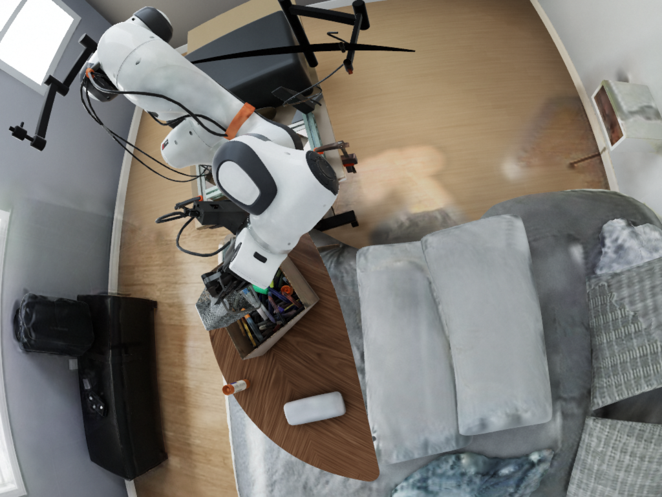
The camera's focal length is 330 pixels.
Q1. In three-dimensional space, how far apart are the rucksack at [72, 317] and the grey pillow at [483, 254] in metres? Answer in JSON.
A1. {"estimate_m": 2.08}

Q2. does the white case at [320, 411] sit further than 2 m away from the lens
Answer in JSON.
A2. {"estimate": false}

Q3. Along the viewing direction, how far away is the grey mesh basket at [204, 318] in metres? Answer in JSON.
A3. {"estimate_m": 0.66}

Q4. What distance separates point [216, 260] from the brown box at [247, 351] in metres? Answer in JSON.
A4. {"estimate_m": 1.35}

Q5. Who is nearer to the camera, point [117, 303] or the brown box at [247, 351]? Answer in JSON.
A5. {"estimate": "brown box at [247, 351]"}

